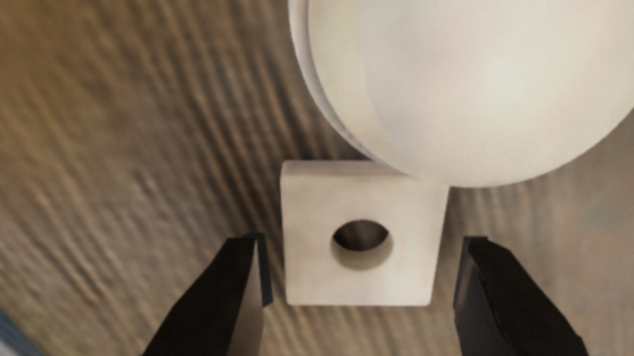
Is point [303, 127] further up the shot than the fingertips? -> Yes.
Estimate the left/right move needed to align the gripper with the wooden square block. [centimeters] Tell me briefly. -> Estimate: 1.0 centimeters left.
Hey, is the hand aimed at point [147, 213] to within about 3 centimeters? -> No.
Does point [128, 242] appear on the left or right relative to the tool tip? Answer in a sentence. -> For point [128, 242], it's left.
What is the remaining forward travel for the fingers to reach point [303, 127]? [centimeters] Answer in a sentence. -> That'd be 1.9 centimeters.
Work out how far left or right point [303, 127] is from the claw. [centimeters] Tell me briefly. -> Around 1.4 centimeters left.
